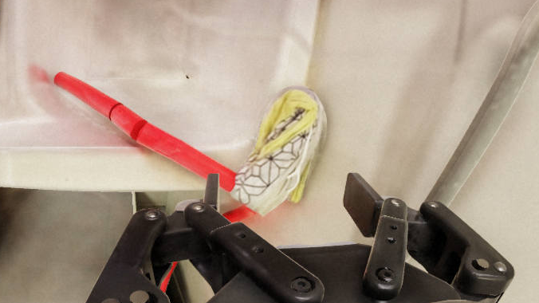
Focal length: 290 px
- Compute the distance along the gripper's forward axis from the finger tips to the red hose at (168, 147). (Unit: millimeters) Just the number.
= 78
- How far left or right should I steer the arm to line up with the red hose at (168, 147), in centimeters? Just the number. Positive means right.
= -8.4
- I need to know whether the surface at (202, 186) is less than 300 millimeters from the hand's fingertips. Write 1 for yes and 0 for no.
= 1
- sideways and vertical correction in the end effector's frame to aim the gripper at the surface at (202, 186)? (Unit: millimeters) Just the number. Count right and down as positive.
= [-59, 56]
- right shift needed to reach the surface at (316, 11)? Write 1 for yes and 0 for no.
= 1
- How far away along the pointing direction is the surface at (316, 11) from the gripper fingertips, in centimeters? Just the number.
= 14.7
